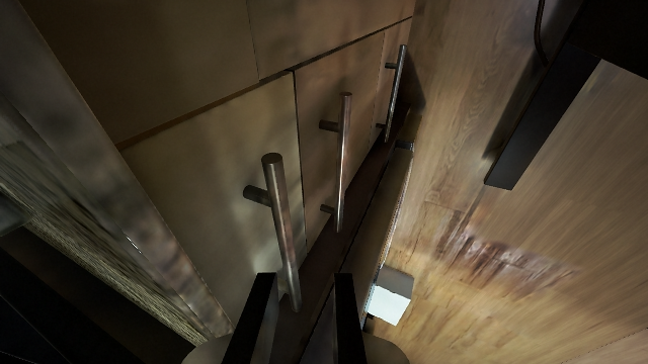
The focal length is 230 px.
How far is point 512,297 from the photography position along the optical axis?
112.8 centimetres

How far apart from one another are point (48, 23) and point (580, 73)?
32.30 inches

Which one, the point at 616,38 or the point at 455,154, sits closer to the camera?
the point at 616,38

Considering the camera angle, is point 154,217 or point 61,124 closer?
point 61,124

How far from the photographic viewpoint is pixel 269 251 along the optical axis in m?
0.220

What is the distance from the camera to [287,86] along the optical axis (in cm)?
17.2

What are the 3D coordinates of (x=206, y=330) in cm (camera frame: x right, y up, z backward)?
(-6.4, -8.0, -12.4)

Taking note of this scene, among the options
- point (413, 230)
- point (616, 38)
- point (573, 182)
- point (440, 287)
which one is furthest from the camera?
point (440, 287)

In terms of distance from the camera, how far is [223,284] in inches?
6.57

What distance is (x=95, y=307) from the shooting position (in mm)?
282

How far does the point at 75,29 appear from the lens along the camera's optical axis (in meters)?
0.067

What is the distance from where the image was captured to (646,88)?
0.559 meters

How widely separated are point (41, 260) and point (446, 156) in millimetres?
1043

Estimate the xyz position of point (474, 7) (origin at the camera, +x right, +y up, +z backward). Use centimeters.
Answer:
(39.7, 46.1, -60.5)

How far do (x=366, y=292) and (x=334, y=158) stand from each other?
7.27 inches

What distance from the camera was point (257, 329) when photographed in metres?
0.066

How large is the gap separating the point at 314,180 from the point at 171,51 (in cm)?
19.6
